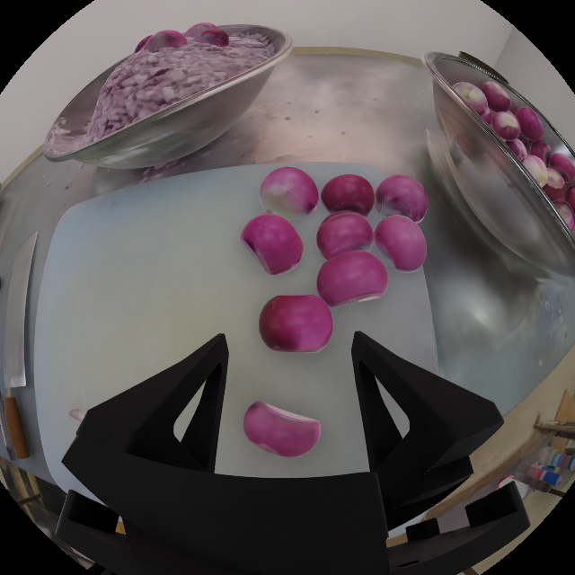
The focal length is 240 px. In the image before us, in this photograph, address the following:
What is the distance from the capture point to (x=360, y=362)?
4.00 inches

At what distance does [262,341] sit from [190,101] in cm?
17.9

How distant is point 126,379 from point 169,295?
79 mm

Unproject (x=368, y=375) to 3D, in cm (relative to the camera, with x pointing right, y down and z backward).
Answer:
(3.7, 4.0, -9.9)

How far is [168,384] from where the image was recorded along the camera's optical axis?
6.1cm

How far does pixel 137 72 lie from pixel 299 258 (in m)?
0.24

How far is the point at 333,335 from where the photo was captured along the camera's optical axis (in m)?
0.16

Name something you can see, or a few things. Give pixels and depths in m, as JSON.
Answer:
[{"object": "onion", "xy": [310, 317], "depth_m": 0.140}, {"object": "steel cleaver", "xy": [22, 272], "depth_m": 0.203}]

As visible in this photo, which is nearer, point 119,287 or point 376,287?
point 376,287

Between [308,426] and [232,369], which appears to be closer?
[308,426]

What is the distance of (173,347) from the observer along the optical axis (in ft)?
0.51

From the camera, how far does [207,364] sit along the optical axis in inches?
3.34

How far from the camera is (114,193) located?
0.20m

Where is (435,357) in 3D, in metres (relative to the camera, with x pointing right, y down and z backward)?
(0.112, 0.053, -0.151)

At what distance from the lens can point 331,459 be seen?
0.437 ft

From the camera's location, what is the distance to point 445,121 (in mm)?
152

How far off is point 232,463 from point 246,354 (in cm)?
8.2
